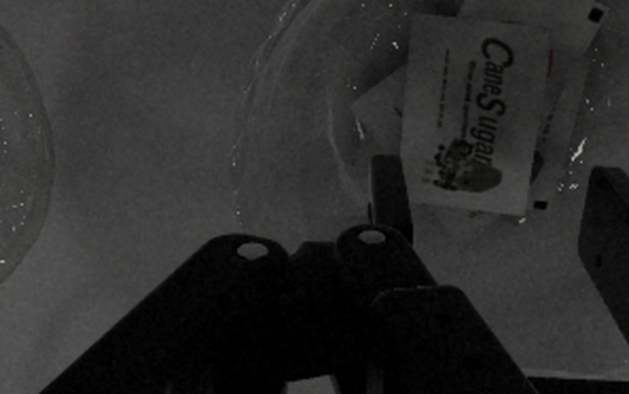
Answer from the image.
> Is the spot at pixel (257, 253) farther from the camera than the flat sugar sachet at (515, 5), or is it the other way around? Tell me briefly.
Probably the flat sugar sachet at (515, 5).
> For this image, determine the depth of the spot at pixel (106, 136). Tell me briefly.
Close to 236 mm.
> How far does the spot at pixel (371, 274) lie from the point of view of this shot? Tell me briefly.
It's roughly 113 mm from the lens.
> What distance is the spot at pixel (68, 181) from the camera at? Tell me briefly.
I'd estimate 243 mm.
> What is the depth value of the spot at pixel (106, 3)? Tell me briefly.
It's roughly 219 mm from the lens.
